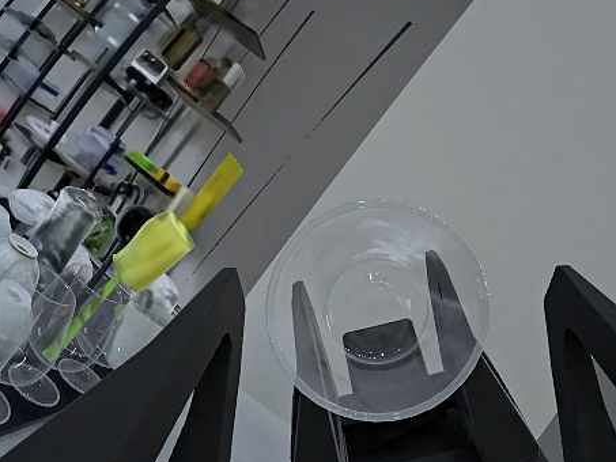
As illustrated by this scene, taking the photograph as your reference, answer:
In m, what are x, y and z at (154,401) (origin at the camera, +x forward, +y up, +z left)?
(0.069, -0.026, 0.023)

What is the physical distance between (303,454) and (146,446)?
9.6 cm

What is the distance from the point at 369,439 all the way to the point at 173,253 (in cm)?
31.1

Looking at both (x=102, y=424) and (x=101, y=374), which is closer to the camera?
(x=102, y=424)

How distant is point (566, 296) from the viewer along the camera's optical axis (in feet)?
0.318

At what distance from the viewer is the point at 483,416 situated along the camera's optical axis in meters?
0.144

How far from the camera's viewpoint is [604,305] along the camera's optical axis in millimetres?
83

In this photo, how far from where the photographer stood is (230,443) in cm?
10.5

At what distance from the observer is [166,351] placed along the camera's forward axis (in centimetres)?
8.0

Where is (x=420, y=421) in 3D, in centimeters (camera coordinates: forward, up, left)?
(19.5, -8.2, -4.6)

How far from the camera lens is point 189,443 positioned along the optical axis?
0.321ft

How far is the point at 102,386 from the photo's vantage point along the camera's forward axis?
7.1 centimetres

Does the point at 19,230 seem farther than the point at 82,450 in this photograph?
Yes

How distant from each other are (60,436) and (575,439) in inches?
3.86

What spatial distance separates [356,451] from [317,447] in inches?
2.39

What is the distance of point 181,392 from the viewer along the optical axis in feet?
0.259

